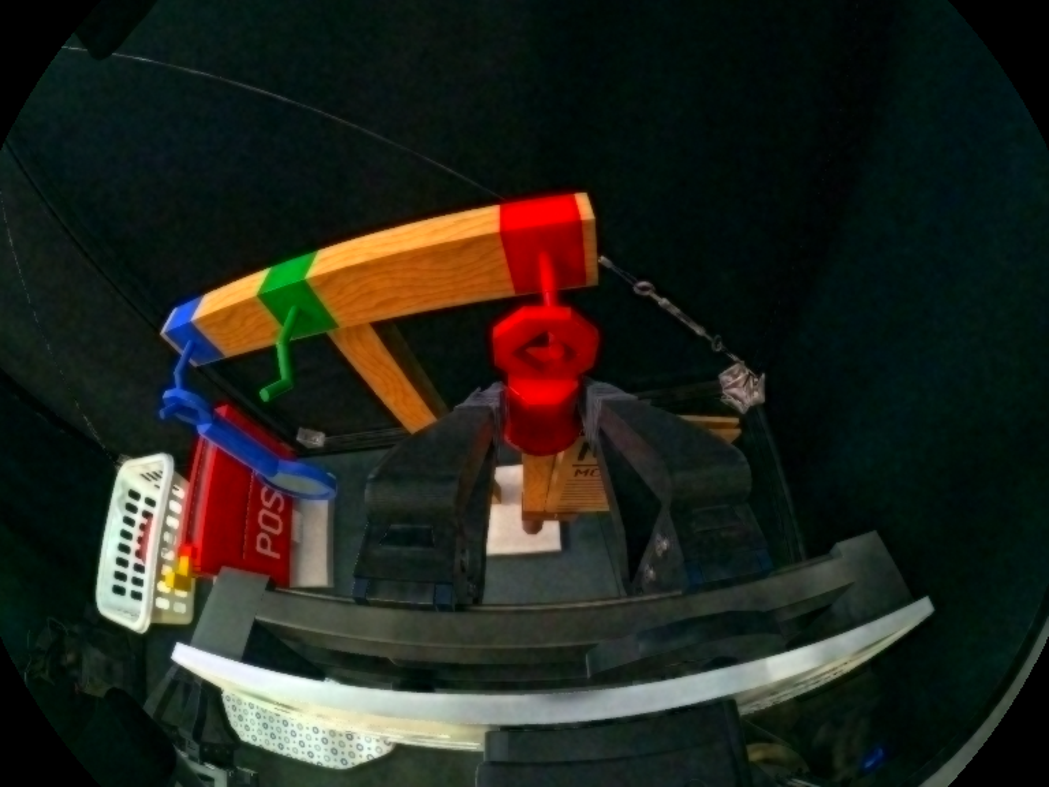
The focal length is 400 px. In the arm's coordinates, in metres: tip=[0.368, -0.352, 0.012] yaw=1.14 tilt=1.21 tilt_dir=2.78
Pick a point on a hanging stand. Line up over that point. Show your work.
Hanging stand: at (444, 272)
Where the gripper would land: (550, 425)
Error right in the picture ≈ -0.032 m
Error up in the picture ≈ 0.039 m
Picture right, in the arm's axes = (cos(yaw), sin(yaw)) = (cos(1.14), sin(1.14)) = (0.418, 0.909)
Picture up, in the arm's axes = (-sin(yaw), cos(yaw)) = (-0.909, 0.418)
Move = error right × picture right + error up × picture up = -0.032 × (0.418, 0.909) + 0.039 × (-0.909, 0.418) = (-0.049, -0.013) m
Goal = tip + move = (0.368, -0.352) + (-0.049, -0.013) = (0.319, -0.365) m
Distance to move = √((-0.049)² + (-0.013)²) = 0.051 m
Lined up before moving (within 0.02 m)? 0.051 ≥ 0.02, so no
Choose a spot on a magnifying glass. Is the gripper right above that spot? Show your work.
Magnifying glass: at (265, 462)
Where the gripper would land: (550, 425)
Error right in the picture ≈ -0.184 m
Error up in the picture ≈ -0.002 m
Picture right, in the arm's axes = (cos(yaw), sin(yaw)) = (cos(1.14), sin(1.14)) = (0.418, 0.909)
Picture up, in the arm's axes = (-sin(yaw), cos(yaw)) = (-0.909, 0.418)
Move = error right × picture right + error up × picture up = -0.184 × (0.418, 0.909) + (-0.002) × (-0.909, 0.418) = (-0.075, -0.168) m
Goal = tip + move = (0.368, -0.352) + (-0.075, -0.168) = (0.293, -0.520) m
Distance to move = √((-0.075)² + (-0.168)²) = 0.184 m
Lined up (within 0.02 m)? 0.184 ≥ 0.02, so no
